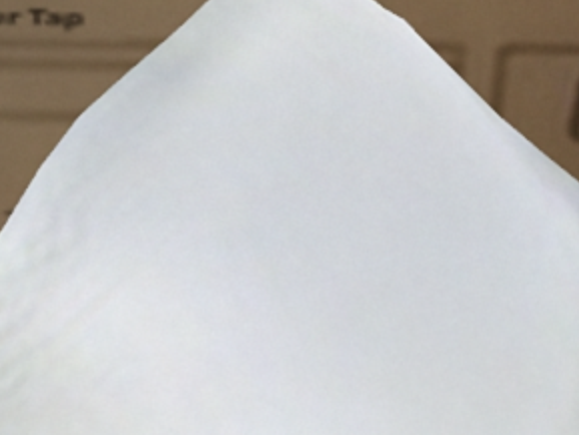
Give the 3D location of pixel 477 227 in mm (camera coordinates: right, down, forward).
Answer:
(13, 1, 111)

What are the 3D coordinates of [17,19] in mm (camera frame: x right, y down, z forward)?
(-70, -51, 393)

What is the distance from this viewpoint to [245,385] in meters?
0.101

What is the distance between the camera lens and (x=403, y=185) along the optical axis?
0.360ft

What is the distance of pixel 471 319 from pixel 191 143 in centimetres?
2.3

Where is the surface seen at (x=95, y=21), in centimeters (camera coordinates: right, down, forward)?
(-4.9, -5.0, 39.3)

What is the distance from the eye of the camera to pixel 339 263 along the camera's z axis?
10.6 cm

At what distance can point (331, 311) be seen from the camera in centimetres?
10.5

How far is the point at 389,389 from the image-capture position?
0.104m

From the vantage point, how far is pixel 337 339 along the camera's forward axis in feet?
0.342

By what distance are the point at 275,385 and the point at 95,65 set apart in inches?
12.07

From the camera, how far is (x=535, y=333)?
11.1 centimetres

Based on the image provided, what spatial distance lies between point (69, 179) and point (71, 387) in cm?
1.7

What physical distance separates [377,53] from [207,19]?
13 mm

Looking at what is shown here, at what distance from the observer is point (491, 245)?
111 mm

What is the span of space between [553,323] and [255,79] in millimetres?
28

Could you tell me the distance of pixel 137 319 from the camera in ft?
0.339
